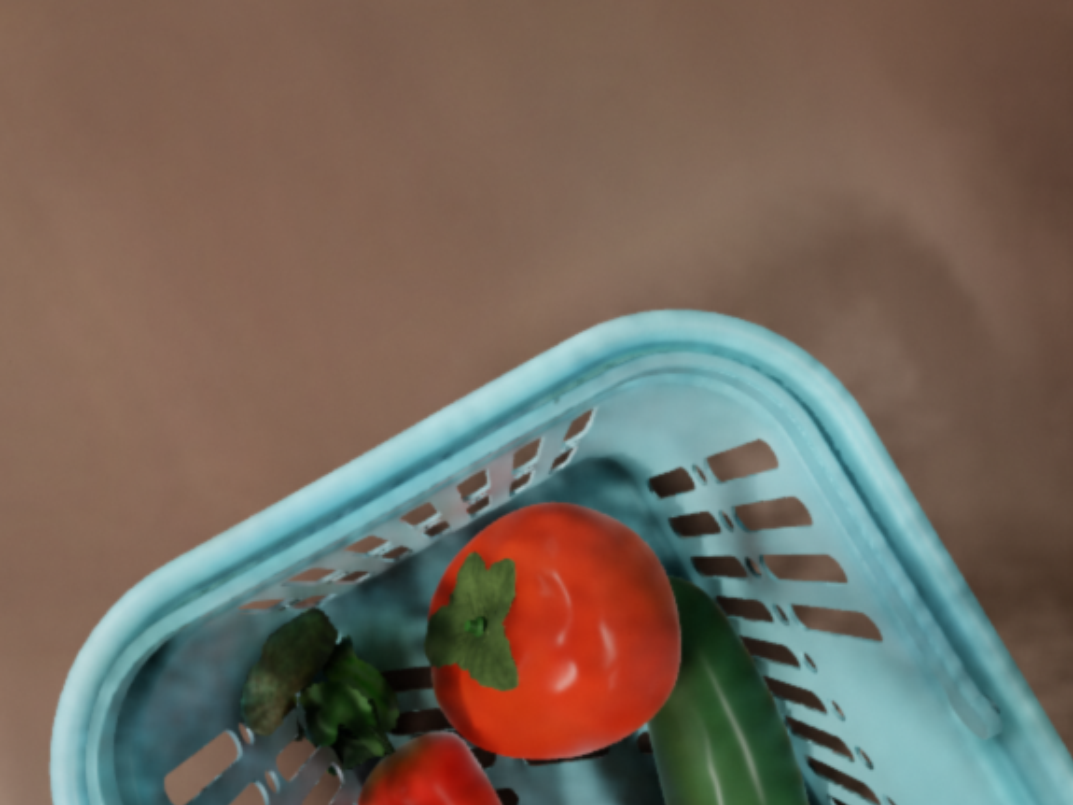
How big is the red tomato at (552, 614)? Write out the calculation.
Real size ≈ 7.9 cm
Edge pixels: (552, 502), (552, 758)
Size in the image = 758 - 502 = 256 px
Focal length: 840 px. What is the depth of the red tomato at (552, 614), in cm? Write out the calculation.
Depth = focal length × real size / size in the image = 840 × 7.9 / 256 = 25.9 cm
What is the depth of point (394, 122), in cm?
34.8
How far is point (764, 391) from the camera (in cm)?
18.9
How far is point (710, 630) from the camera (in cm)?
29.3
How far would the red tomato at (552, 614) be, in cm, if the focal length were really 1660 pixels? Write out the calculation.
Depth = focal length × real size / size in the image = 1660 × 7.9 / 256 = 51.2 cm
